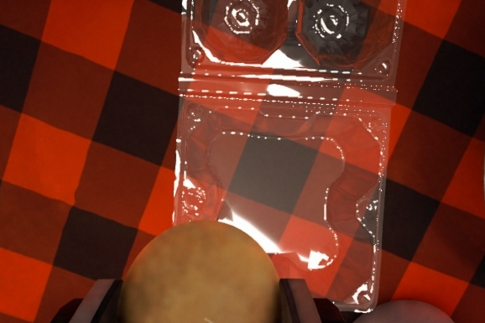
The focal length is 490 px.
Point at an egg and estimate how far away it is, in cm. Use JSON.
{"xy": [221, 309], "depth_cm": 10.6}
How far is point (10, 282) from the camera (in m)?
0.297
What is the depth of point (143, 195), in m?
0.285
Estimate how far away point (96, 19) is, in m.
0.259
